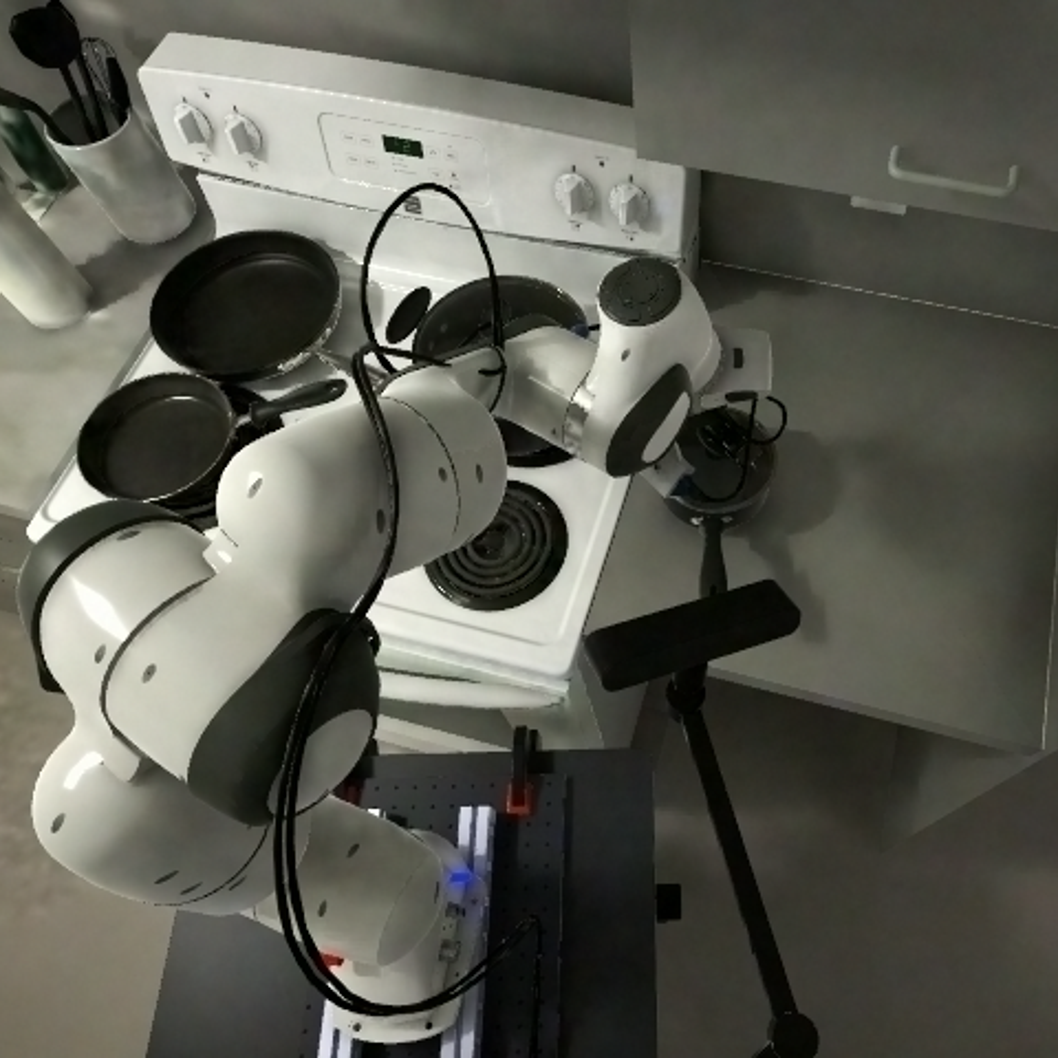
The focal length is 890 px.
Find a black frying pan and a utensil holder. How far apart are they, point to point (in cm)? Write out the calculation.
Black frying pan: pixel (245, 316), depth ≈ 130.8 cm
Utensil holder: pixel (144, 197), depth ≈ 131.9 cm
Difference in the image plane ≈ 23.8 cm
Depth difference = 131.9 - 130.8 = 1.1 cm
Straight-line distance = sqrt(difference in the image plane^2 + depth difference^2) = sqrt(23.8^2 + 1.1^2) = 23.8 cm
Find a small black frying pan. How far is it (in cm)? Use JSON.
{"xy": [186, 424], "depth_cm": 122.5}
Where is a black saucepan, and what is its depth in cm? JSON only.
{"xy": [708, 523], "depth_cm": 106.6}
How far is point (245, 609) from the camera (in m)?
0.467
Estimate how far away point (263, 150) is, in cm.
120.8
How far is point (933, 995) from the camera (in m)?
1.715
